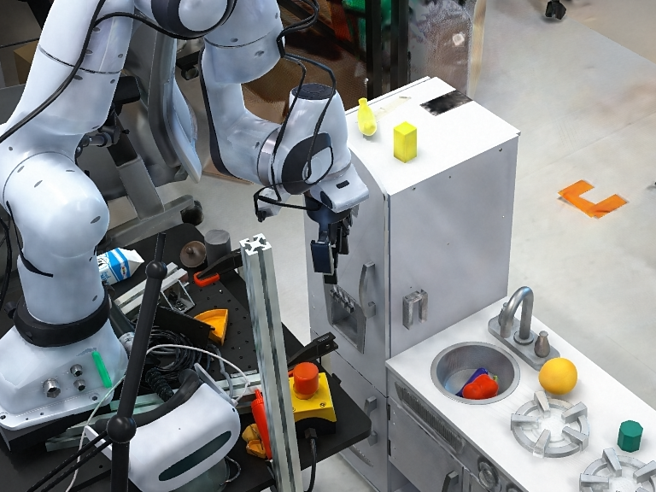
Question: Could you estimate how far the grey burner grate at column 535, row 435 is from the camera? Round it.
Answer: 7 ft

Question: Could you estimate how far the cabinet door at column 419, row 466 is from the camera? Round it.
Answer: 8 ft

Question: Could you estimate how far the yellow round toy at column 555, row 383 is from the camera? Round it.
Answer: 7 ft

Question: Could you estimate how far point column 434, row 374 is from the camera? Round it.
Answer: 8 ft

